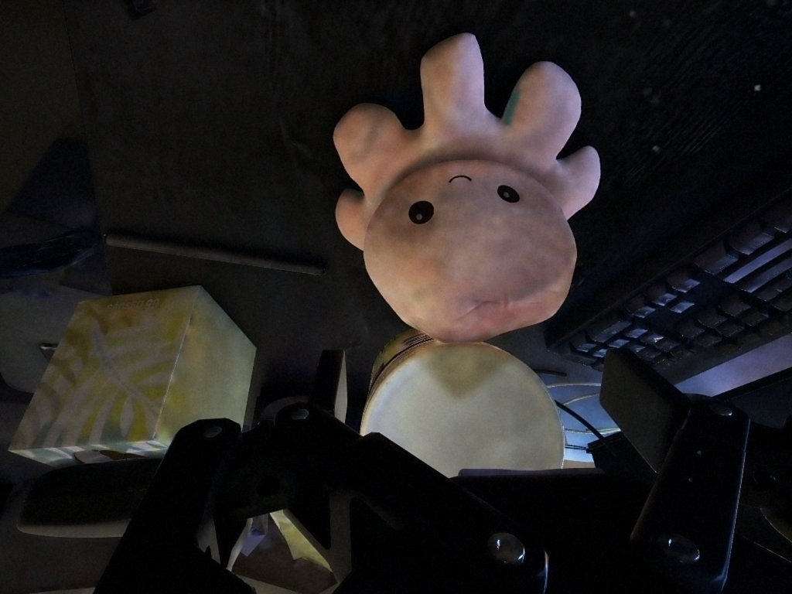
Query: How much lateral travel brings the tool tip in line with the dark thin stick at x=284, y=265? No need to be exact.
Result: Left by 4 inches
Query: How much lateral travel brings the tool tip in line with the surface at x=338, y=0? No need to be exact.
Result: Left by 2 inches
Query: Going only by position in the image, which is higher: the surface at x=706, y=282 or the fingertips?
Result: The surface at x=706, y=282
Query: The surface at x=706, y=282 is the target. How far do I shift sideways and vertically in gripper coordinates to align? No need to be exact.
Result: Right by 8 inches, then down by 1 inch
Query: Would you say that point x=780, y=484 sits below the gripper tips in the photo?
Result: Yes
